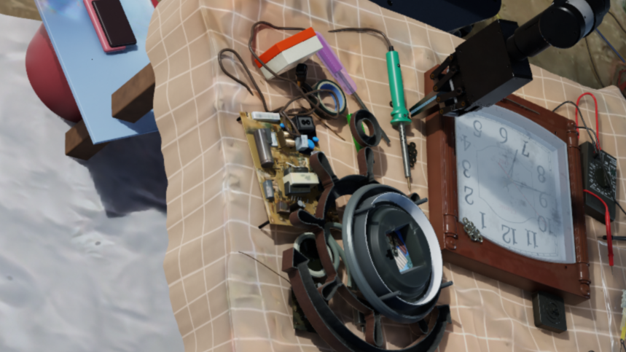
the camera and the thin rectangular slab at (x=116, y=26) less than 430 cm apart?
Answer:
Yep
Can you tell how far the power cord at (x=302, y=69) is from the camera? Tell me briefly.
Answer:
I'd estimate 213 cm.
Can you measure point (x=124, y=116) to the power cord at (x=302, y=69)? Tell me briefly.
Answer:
Straight line: 42 cm.
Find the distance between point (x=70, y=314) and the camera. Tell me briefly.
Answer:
Around 241 cm.
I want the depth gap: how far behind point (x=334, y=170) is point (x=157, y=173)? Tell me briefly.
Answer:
50 cm.
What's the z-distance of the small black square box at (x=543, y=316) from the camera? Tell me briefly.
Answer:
Looks like 227 cm.
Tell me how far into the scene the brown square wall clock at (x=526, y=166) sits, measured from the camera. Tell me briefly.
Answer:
About 235 cm.
